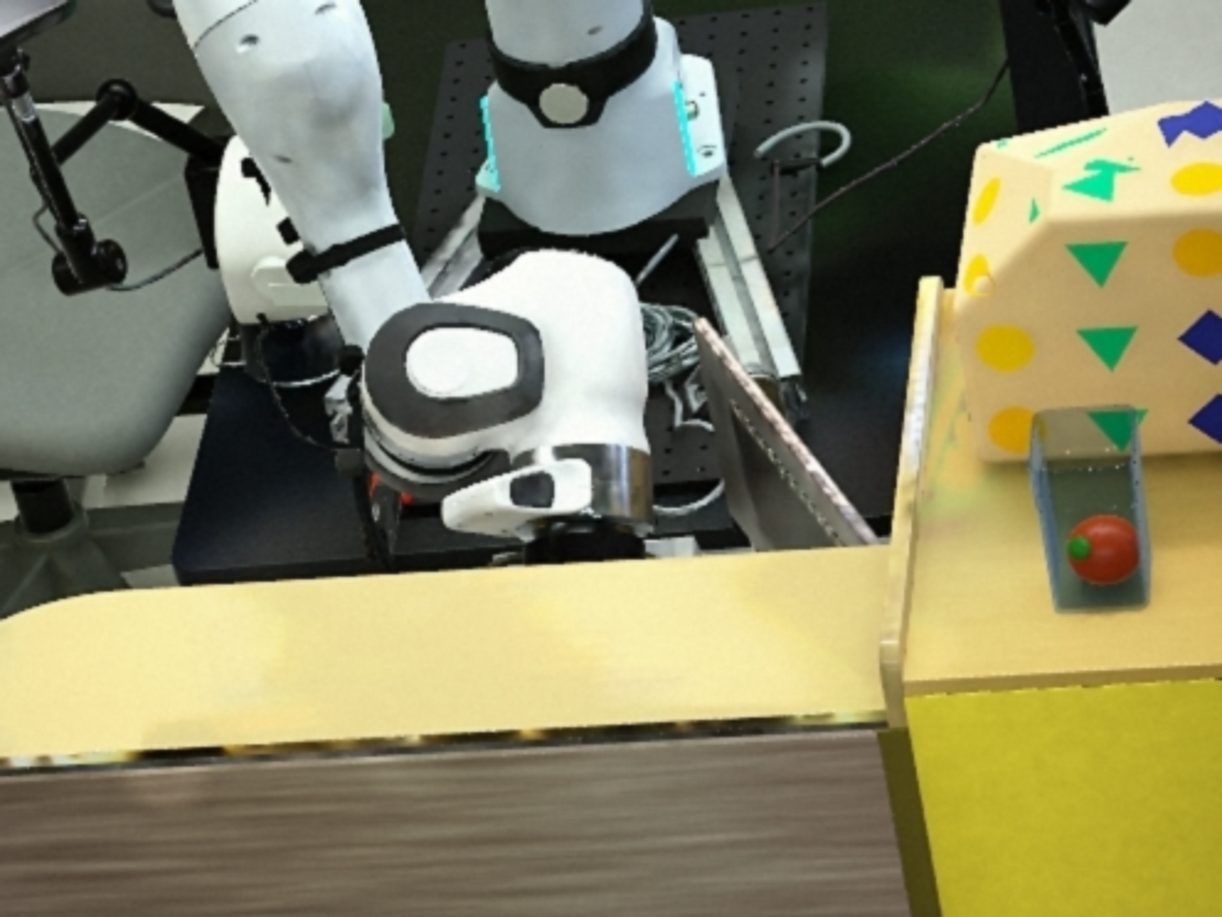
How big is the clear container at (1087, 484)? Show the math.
Real size ≈ 12.0 cm
Edge pixels: (1079, 406), (1100, 613)
Apparent size = sqrt((1100 - 1079)^2 + (613 - 406)^2) = 208 px
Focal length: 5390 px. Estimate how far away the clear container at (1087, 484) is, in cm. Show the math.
Distance = focal length * real size / apparent size = 5390 * 12.0 / 208 = 311.0 cm
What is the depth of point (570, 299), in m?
3.345
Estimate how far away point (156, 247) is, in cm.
451.1
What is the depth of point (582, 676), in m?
3.180
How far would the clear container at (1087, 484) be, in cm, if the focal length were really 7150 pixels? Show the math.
Distance = focal length * real size / apparent size = 7150 * 12.0 / 208 = 412.5 cm
